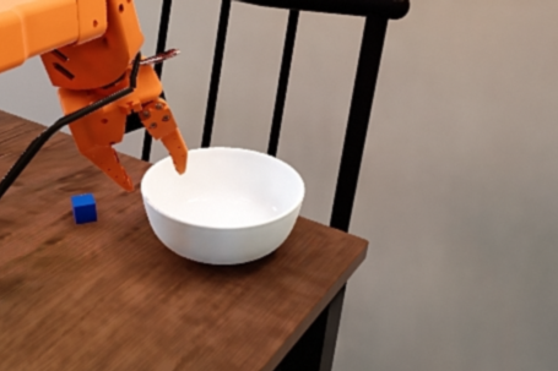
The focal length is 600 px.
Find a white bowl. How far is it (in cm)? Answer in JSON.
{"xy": [236, 191], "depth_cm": 55.9}
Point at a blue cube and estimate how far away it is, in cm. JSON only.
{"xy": [80, 208], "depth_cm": 53.2}
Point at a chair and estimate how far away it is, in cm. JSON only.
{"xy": [367, 67], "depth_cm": 62.1}
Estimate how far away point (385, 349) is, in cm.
101.5
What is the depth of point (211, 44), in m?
0.947
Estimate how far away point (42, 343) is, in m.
0.413
